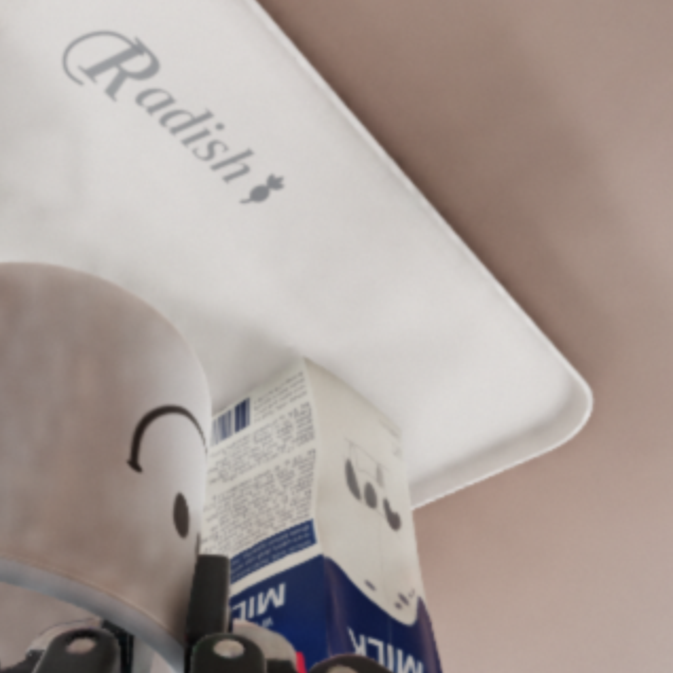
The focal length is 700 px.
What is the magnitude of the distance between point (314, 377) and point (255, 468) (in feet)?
0.159

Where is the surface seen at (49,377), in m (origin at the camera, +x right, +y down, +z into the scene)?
(-0.057, 0.008, 0.133)

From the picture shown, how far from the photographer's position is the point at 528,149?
268 millimetres

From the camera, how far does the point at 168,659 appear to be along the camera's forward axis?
12.0cm

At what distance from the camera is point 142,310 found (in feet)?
0.537

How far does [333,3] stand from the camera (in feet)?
0.738

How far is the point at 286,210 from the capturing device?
27.0cm

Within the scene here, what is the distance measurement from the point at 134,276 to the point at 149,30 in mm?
99

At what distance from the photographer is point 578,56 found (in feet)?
0.810

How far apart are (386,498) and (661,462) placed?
0.176 m

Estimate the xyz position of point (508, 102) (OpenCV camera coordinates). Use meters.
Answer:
(0.055, -0.078, 0.255)

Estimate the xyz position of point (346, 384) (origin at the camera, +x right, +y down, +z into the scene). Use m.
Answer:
(0.002, 0.023, 0.336)

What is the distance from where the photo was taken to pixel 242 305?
299mm

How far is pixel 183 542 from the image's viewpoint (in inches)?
5.51

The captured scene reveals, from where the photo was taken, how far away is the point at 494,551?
0.456 meters
